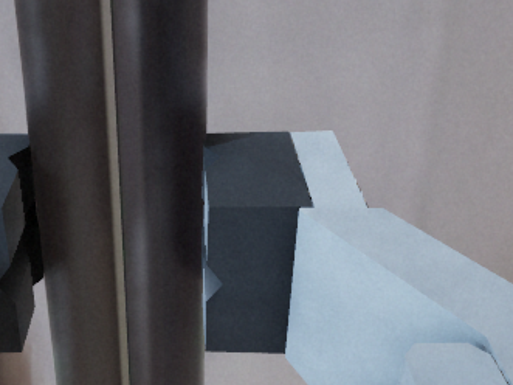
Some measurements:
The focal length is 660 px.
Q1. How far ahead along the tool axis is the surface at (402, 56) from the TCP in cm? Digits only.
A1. 7.1

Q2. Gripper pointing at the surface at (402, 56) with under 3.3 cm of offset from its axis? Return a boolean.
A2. false

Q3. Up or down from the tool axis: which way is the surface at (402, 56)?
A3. down

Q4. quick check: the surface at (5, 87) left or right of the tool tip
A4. left

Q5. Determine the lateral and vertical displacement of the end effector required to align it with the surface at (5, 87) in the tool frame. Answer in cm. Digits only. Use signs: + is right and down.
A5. [-3.3, 1.9]

